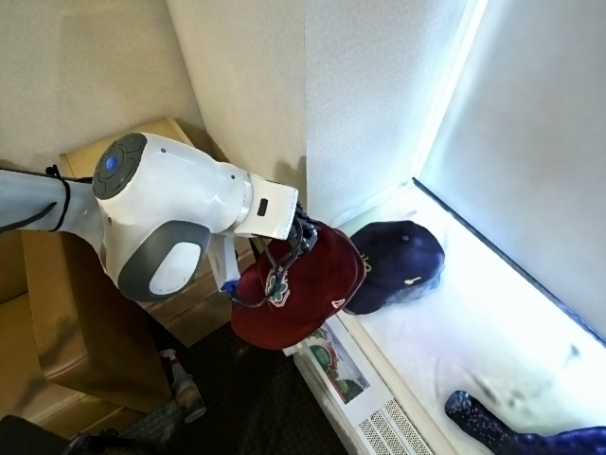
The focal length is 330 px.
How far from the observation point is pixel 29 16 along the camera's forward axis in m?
0.857

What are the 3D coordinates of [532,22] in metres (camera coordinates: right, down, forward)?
(0.360, -0.322, 0.518)

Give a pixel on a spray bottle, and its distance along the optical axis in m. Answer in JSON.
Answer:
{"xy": [183, 392], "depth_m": 1.286}

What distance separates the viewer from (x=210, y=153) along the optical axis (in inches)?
57.69

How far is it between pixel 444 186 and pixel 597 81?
37.5 cm

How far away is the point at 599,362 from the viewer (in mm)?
668

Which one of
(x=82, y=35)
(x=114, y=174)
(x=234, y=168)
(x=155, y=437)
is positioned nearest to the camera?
(x=114, y=174)

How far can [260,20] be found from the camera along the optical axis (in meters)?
0.528

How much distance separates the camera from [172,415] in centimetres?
131.2

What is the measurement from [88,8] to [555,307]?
1401 mm

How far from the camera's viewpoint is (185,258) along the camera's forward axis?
34.9cm

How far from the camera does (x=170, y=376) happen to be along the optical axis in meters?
1.394

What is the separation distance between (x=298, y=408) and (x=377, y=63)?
49.70 inches

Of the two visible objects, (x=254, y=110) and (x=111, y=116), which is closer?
(x=254, y=110)

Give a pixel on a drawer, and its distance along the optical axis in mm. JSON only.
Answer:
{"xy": [194, 320], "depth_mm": 1266}

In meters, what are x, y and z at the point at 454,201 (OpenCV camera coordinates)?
(0.379, -0.065, 0.824)

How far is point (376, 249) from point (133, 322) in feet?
3.250

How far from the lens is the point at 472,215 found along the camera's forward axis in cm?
79.7
